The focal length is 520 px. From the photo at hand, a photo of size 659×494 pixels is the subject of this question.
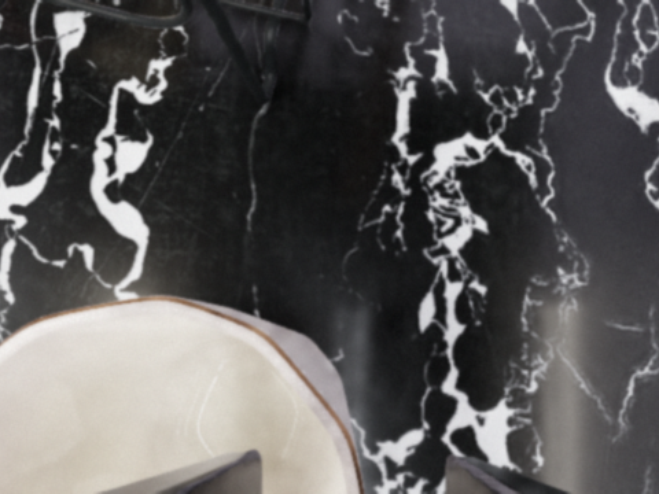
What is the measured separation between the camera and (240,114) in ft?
0.739

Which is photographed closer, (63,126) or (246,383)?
(246,383)

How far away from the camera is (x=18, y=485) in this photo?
0.128m

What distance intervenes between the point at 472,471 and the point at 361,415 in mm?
139

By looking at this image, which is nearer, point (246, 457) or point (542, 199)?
point (246, 457)

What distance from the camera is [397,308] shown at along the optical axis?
0.694 feet

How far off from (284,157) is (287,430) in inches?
4.29

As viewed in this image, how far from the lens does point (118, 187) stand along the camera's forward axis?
0.224 metres

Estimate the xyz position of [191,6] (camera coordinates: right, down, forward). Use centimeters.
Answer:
(-3.7, -6.6, 14.6)

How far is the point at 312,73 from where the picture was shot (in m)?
0.226

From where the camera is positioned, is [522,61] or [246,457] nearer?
[246,457]

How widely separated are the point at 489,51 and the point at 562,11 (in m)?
0.038

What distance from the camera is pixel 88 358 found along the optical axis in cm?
13.2

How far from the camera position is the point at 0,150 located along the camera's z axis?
22.8 centimetres

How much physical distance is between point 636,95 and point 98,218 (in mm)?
233

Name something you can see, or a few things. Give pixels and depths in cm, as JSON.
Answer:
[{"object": "black wire dish rack", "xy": [275, 18], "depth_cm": 20.3}]

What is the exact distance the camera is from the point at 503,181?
0.708ft

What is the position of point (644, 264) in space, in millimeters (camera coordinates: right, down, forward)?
(131, 7, 208)
